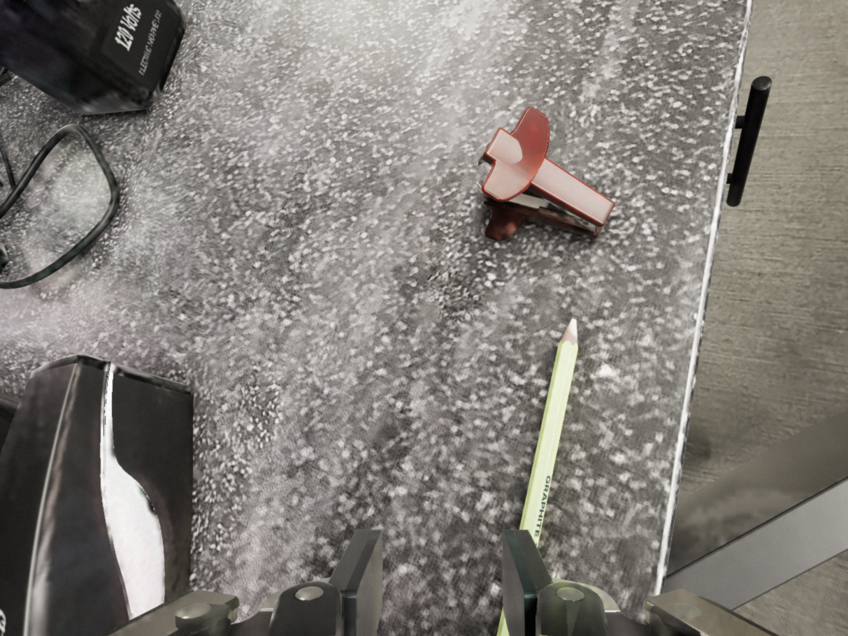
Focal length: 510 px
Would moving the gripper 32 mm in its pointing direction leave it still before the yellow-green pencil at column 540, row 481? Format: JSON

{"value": true}

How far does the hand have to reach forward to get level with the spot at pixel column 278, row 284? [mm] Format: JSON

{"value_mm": 128}

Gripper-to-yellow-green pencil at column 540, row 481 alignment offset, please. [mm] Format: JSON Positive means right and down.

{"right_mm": 35, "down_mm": -12}

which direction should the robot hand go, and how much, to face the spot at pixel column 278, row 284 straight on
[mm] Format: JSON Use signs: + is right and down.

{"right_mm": -88, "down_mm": -95}

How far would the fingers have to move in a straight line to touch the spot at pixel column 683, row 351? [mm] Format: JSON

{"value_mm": 114}

